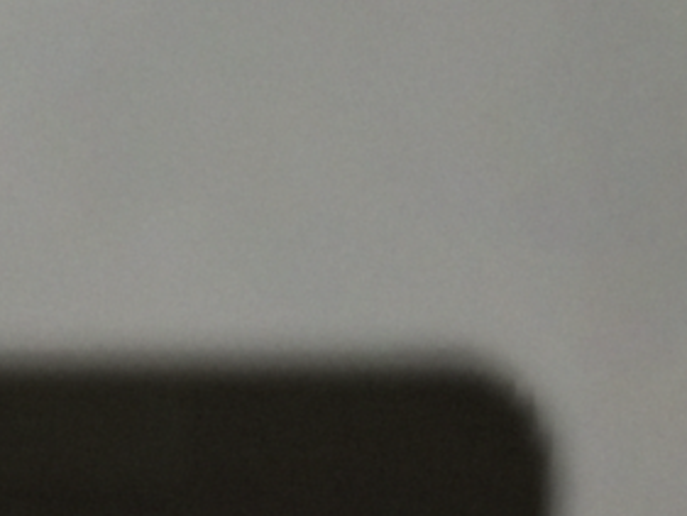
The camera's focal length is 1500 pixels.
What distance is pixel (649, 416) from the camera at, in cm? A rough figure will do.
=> 9 centimeters
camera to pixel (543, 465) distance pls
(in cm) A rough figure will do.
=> 9 centimeters
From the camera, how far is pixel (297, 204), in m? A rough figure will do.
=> 0.09 meters
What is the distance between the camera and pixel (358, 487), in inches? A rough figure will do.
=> 4 inches
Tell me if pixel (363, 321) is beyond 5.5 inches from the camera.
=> no
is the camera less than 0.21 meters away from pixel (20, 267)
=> yes
